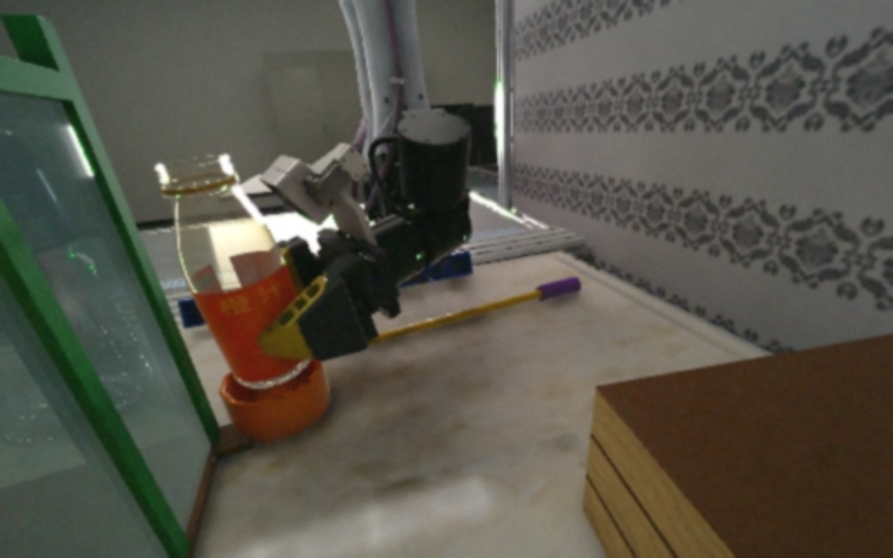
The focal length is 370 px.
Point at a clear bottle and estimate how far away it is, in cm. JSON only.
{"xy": [210, 210], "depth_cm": 20.6}
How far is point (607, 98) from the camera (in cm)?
52.8
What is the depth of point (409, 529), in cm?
19.6
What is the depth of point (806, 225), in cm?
32.7
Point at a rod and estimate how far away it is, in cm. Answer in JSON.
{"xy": [555, 286], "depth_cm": 42.2}
